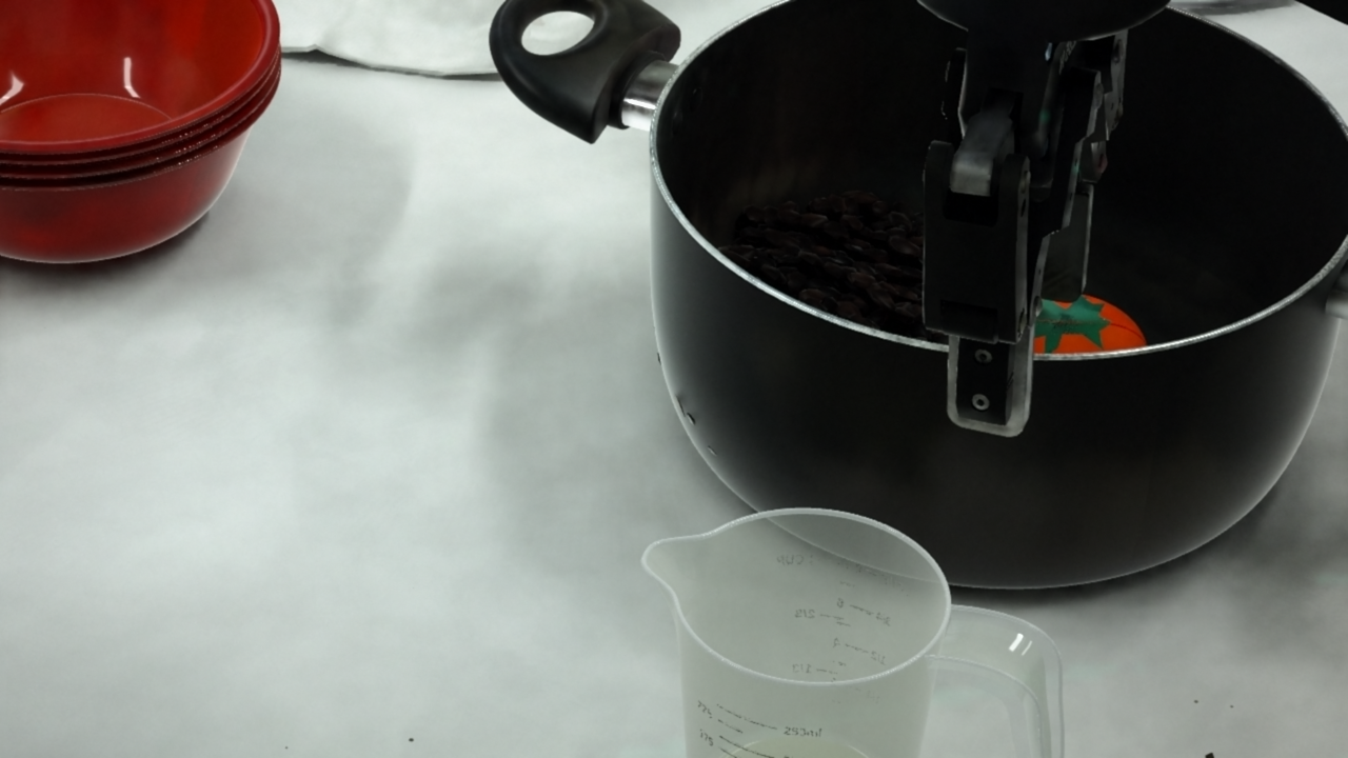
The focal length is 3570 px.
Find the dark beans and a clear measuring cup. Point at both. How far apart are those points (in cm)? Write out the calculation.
Dark beans: pixel (780, 228), depth: about 132.0 cm
Clear measuring cup: pixel (829, 615), depth: about 110.6 cm
Offset in the image plane: about 12.9 cm
Depth offset = 132.0 - 110.6 = 21.4 cm
Total distance = sqrt(offset in the image plane^2 + depth offset^2) = sqrt(12.9^2 + 21.4^2) = 25.0 cm
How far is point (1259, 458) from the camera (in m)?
1.19
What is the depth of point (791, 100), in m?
1.32
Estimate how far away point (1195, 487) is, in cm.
117.1
